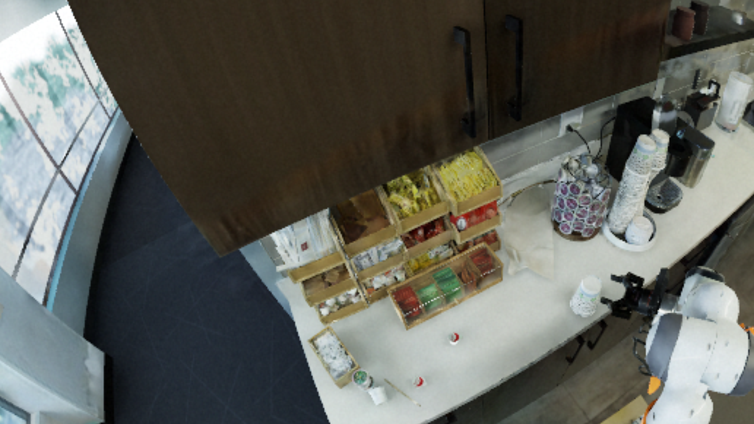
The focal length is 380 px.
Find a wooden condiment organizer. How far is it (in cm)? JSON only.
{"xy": [360, 230], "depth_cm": 109.5}
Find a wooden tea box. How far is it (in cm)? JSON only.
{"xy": [414, 298], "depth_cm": 114.8}
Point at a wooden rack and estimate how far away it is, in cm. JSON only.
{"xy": [462, 218], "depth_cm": 118.8}
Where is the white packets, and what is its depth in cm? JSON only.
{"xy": [335, 356], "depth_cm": 108.7}
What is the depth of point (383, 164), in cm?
70.8
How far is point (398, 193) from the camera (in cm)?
109.3
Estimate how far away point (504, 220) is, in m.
1.441
